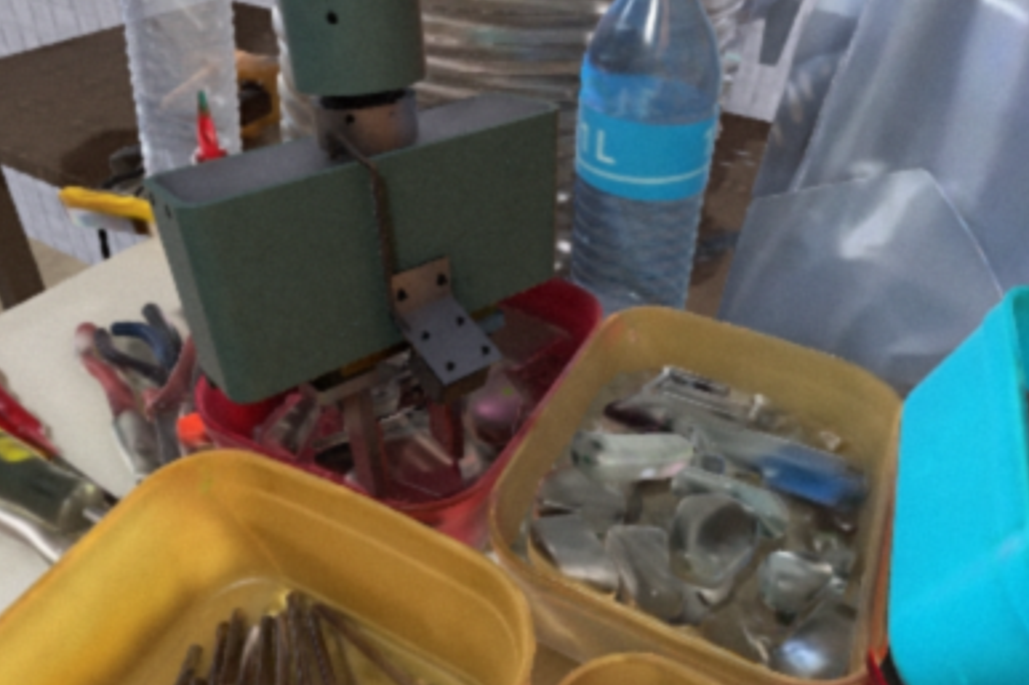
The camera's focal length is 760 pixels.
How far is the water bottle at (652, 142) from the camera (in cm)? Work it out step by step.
Physical size: about 7.9 cm
Opposite edges: (575, 135), (711, 149)
Apparent size = sqrt((711 - 575)^2 + (149 - 135)^2) = 137 px
Distance = focal length * physical size / apparent size = 760 * 7.9 / 137 = 43.8 cm
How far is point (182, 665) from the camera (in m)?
0.292
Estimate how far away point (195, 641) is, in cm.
30.6
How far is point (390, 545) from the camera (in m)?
0.273
